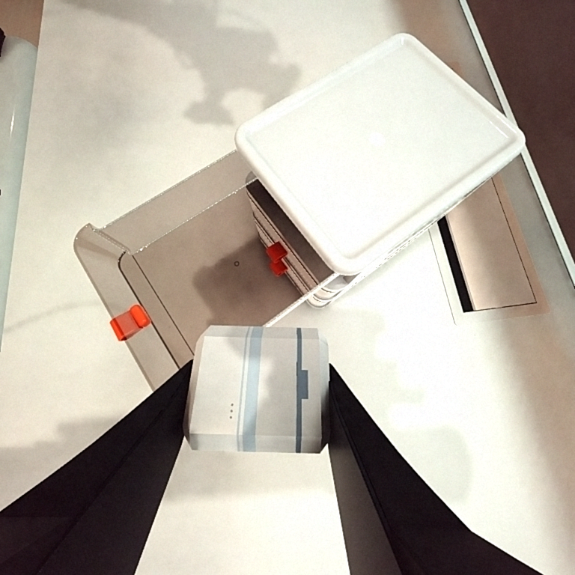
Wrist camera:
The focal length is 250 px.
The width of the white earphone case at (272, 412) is 52 millimeters.
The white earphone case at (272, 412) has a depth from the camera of 87 millimeters.
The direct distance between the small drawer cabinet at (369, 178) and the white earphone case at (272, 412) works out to 152 millimeters.
